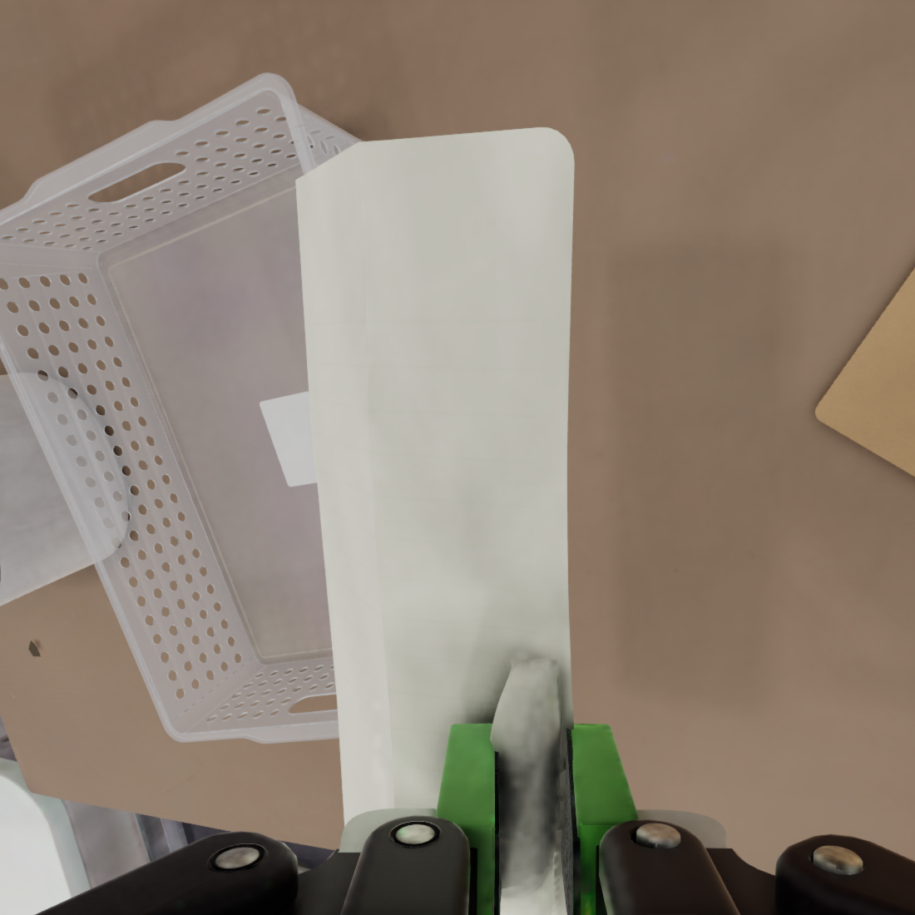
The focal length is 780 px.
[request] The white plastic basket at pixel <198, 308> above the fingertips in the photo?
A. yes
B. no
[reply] A
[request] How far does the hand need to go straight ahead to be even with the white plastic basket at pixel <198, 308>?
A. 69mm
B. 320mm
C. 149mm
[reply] B
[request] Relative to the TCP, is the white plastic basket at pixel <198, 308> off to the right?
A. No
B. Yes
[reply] A
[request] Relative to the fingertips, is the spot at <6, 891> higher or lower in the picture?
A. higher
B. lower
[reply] B
